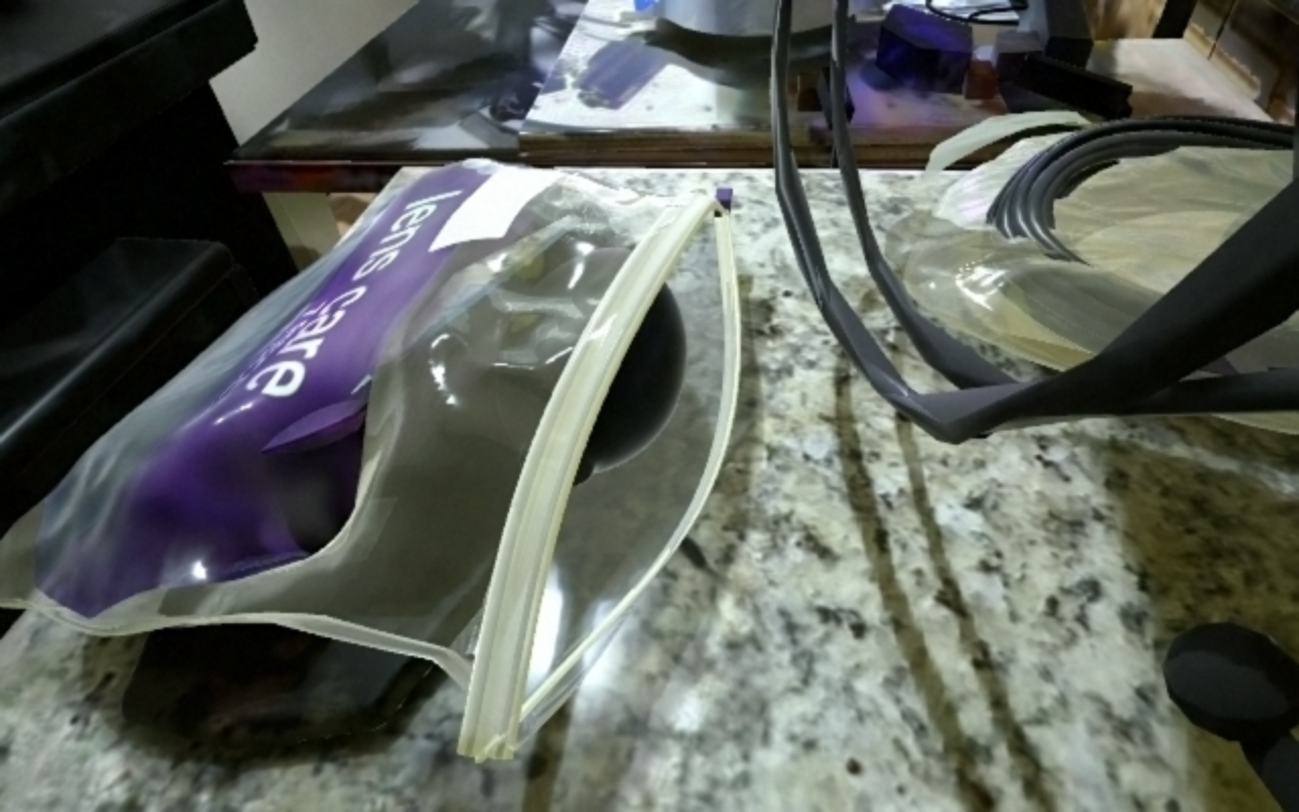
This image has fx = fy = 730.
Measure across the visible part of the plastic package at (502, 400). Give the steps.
Real size: about 18.6 cm
Edges: (170, 733), (708, 195)
Size in the image = sqrt((708 - 170)^2 + (733 - 195)^2) = 761 px
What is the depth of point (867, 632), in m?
0.180
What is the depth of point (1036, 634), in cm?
17.6
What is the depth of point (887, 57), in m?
0.456
